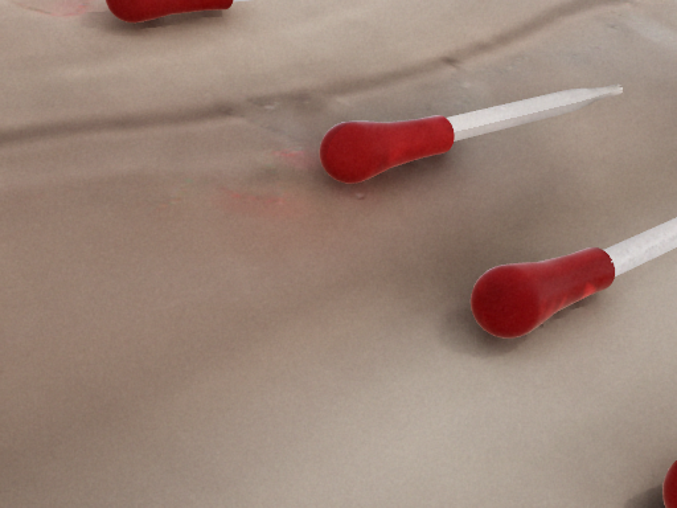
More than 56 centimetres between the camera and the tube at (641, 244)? No.
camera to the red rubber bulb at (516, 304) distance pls 20.7 centimetres.
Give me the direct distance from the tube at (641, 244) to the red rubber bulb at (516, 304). 5.0 centimetres.
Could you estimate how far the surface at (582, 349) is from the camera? 22.0 centimetres.
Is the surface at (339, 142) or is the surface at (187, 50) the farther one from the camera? The surface at (187, 50).
